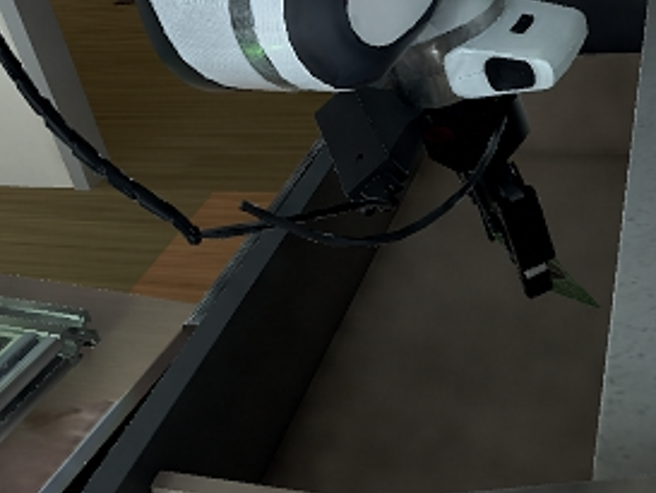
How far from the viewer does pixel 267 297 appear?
23.86 inches

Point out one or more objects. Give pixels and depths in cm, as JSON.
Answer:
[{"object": "mint tea sachet", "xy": [561, 282], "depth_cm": 64.5}]

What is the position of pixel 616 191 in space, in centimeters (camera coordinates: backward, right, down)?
(-84.4, 30.1, -5.8)

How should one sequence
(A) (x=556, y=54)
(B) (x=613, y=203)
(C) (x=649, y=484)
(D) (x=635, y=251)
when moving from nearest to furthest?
(C) (x=649, y=484) < (D) (x=635, y=251) < (A) (x=556, y=54) < (B) (x=613, y=203)

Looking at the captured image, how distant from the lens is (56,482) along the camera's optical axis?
63.8cm

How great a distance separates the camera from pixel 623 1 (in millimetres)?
852

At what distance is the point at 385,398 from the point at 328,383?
5.4 cm

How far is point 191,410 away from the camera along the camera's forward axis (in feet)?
1.682

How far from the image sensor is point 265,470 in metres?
0.614

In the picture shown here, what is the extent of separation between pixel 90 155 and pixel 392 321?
392mm

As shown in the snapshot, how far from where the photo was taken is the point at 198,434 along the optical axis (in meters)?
0.522

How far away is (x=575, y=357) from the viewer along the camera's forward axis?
65.4cm

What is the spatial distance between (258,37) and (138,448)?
0.236 m

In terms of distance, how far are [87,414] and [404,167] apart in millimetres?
356

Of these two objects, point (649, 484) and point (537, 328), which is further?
point (537, 328)

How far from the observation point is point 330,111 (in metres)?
0.598

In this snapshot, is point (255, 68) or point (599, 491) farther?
point (255, 68)

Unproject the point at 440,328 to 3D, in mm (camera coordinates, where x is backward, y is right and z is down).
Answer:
(-715, 99, 72)
